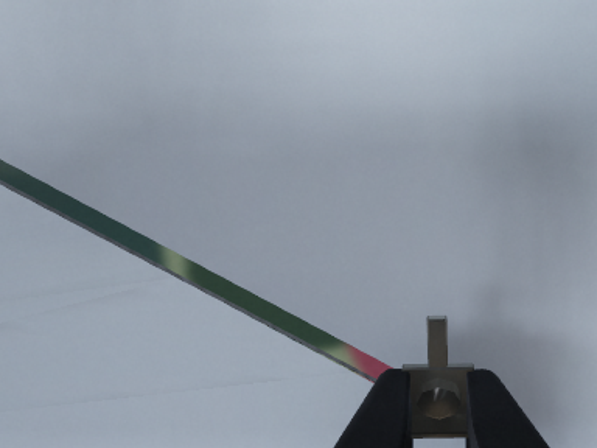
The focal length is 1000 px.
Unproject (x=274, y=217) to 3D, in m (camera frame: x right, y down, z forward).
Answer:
(-0.003, -0.001, 0.134)

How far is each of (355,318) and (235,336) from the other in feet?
0.058

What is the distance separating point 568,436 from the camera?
149mm

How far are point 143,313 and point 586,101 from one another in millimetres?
68

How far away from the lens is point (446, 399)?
11.0 cm

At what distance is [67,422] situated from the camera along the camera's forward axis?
0.157m

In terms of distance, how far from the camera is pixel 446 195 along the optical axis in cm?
12.9

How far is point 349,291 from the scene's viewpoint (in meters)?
0.139

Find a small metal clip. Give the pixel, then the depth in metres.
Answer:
[448, 409], 0.111 metres

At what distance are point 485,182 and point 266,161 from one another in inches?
1.11

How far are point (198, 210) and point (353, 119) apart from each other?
0.025 meters

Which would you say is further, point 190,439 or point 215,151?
point 190,439

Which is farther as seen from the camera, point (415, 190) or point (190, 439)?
point (190, 439)

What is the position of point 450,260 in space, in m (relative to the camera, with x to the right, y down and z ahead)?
(0.020, 0.005, 0.134)

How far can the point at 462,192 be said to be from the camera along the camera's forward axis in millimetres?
129

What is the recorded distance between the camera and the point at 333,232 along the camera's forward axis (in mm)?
134

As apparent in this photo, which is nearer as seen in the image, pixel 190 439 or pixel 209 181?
pixel 209 181

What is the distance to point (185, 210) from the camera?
0.134 meters
